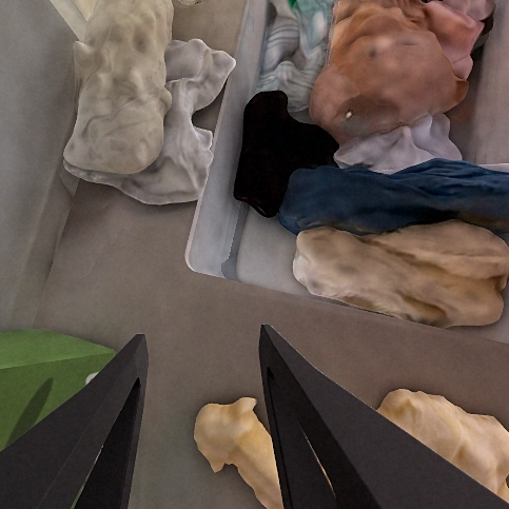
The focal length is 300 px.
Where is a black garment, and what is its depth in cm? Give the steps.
Pixel: (268, 162)
Endpoints: (235, 199), (303, 123)
Apparent size = √((303 − 235)² + (199 − 123)²) = 102 px
Real size ≈ 14.5 cm
Distance from the camera = focal length × real size ÷ apparent size = 300 × 14.5 ÷ 102 = 42.6 cm
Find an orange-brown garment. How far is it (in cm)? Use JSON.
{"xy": [390, 38], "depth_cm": 36.3}
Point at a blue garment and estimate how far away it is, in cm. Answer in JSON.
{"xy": [439, 179], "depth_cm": 26.8}
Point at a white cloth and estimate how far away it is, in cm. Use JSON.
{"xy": [184, 173], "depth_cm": 28.9}
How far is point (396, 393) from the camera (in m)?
0.24
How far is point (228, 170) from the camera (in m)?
0.40
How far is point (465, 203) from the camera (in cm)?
25.9
